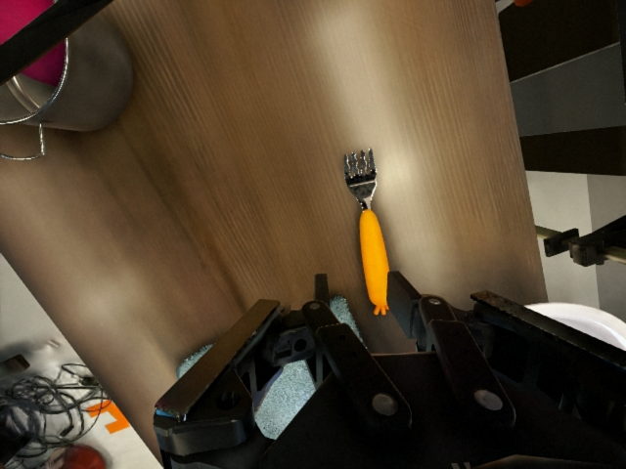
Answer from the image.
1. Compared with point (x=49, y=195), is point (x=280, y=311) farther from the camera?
No
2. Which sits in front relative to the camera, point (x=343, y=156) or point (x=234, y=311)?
Point (x=343, y=156)
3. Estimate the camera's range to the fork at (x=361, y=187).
Roughly 238mm
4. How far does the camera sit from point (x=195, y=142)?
Roughly 225mm
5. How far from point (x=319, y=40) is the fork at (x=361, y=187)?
Roughly 115mm
